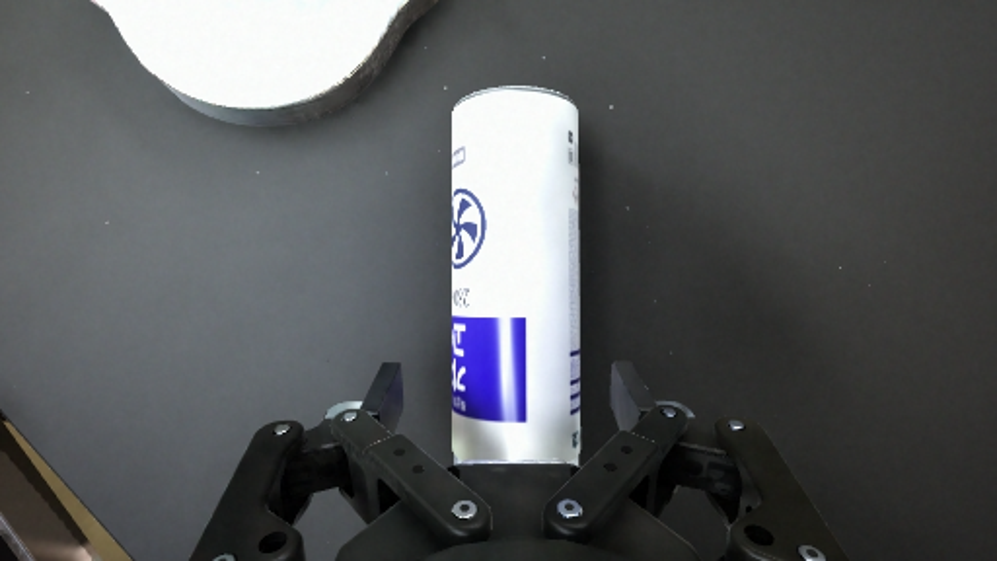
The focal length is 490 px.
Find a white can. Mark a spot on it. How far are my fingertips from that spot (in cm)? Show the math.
Where the fingertips would meet: pixel (507, 368), depth ≈ 21.3 cm
White can: pixel (505, 306), depth ≈ 20.5 cm
Ahead = object depth - fingertip depth = 20.5 - 21.3 = -0.8 cm
Right of the fingertips ≈ -0.1 cm
Down from the fingertips ≈ -2.7 cm
Total distance = sqrt(ahead^2 + right^2 + down^2) = sqrt((-0.8)^2 + (-0.1)^2 + (-2.7)^2) = 2.8 cm
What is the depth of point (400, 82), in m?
0.27
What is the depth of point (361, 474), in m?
0.14
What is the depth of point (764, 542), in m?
0.11
